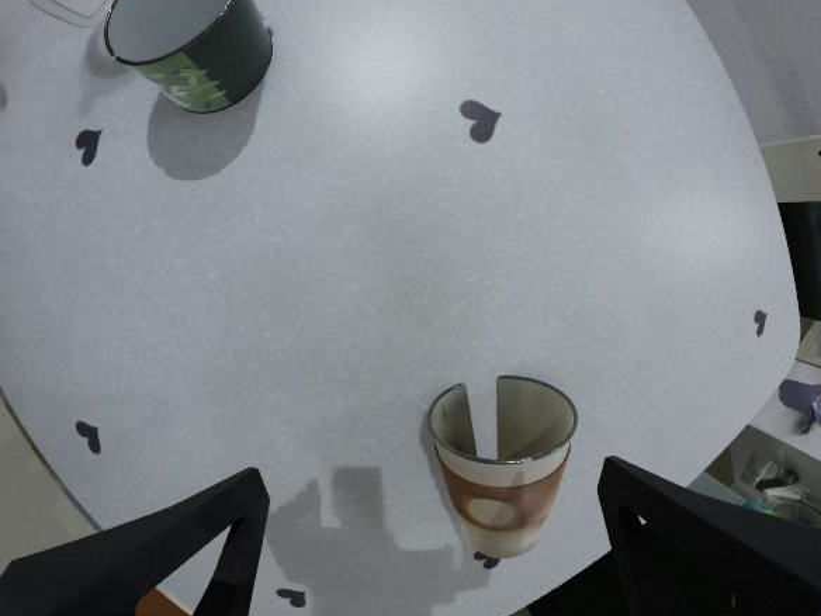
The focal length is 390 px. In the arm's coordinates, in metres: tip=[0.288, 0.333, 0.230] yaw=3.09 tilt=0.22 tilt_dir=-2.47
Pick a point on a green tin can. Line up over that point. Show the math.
Green tin can: pixel (205, 56)
Where the gripper would land: (394, 357)
Gap right in the image ≈ -0.089 m
Gap up in the image ≈ 0.163 m
Image right, in the arm's axes = (cos(yaw), sin(yaw)) = (cos(3.09), sin(3.09)) = (-0.999, 0.052)
Image up, in the arm's axes = (-sin(yaw), cos(yaw)) = (-0.052, -0.999)
Move = gap right * image right + gap up * image up = -0.089 * (-0.999, 0.052) + 0.163 * (-0.052, -0.999) = (0.080, -0.167) m
New position = tip + move = (0.288, 0.333) + (0.080, -0.167) = (0.368, 0.166) m
Length of the move = sqrt(0.080^2 + (-0.167)^2) = 0.185 m
Lined up already (within 0.02 m)? 0.185 >= 0.02, so no
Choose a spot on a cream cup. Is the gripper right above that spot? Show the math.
Cream cup: pixel (527, 419)
Where the gripper would land: (394, 357)
Gap right in the image ≈ 0.083 m
Gap up in the image ≈ -0.047 m
Image right, in the arm's axes = (cos(yaw), sin(yaw)) = (cos(3.09), sin(3.09)) = (-0.999, 0.052)
Image up, in the arm's axes = (-sin(yaw), cos(yaw)) = (-0.052, -0.999)
Move = gap right * image right + gap up * image up = 0.083 * (-0.999, 0.052) + (-0.047) * (-0.052, -0.999) = (-0.080, 0.051) m
New position = tip + move = (0.288, 0.333) + (-0.080, 0.051) = (0.208, 0.384) m
Length of the move = sqrt((-0.080)^2 + 0.051^2) = 0.095 m
Lined up (within 0.02 m)? 0.095 >= 0.02, so no
